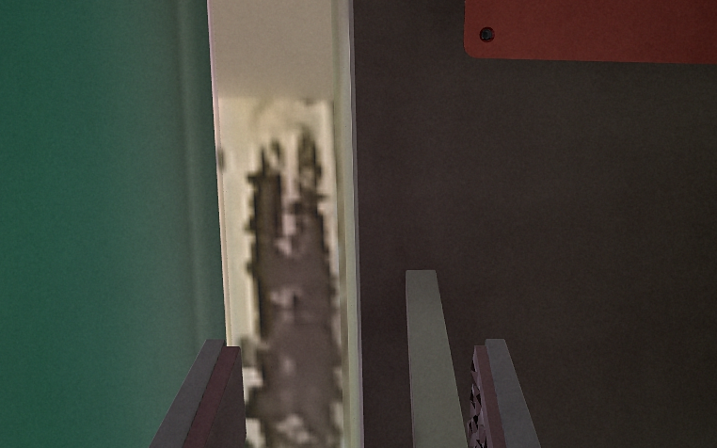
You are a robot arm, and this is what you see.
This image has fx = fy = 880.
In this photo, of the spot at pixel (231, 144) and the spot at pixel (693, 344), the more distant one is the spot at pixel (693, 344).
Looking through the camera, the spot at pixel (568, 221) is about 1.005 m away.
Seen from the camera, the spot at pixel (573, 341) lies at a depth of 1.034 m.
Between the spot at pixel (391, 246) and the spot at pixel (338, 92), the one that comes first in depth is the spot at pixel (338, 92).
